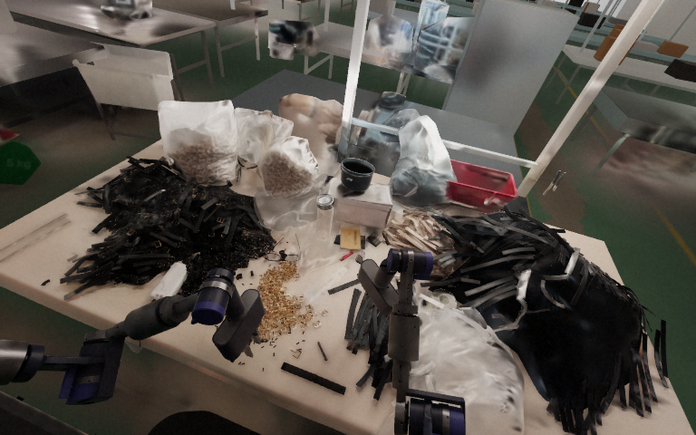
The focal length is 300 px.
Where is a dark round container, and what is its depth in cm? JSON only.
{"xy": [351, 178], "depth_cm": 132.7}
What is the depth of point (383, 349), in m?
0.967
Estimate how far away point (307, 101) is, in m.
1.643
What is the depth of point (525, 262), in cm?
107.2
